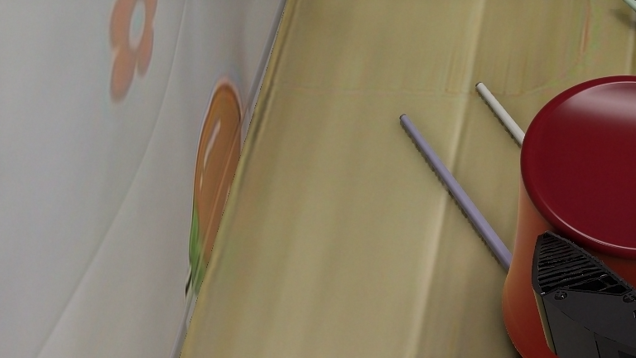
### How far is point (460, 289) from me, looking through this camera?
645 mm

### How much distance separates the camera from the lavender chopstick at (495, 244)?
650 mm

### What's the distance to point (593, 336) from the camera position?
450 mm

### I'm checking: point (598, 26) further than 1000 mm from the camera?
No

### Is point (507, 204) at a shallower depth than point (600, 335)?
No

